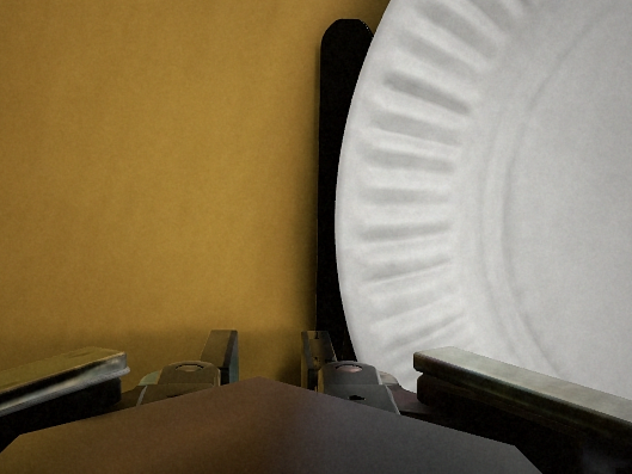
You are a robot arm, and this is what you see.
> would 20 mm of forward travel leave the gripper short of the surface at <276, 343>
Answer yes or no.
No.
> is the gripper right of the surface at <556, 222>
Answer yes or no.
No.
> Determine the lateral and vertical displacement of the end effector required to align it with the surface at <559, 139> in the gripper's own frame. Tell me briefly.
You'd go 75 mm to the right and 59 mm up.
> what correction lines the end effector up with the surface at <276, 343>? horizontal and vertical
Tell me briefly.
Roughly 1 mm to the right and 4 mm up.
> What is the projected distance from the fingertips to the surface at <556, 222> along the approach direction? Tell me briefly.
8 mm in the pointing direction.
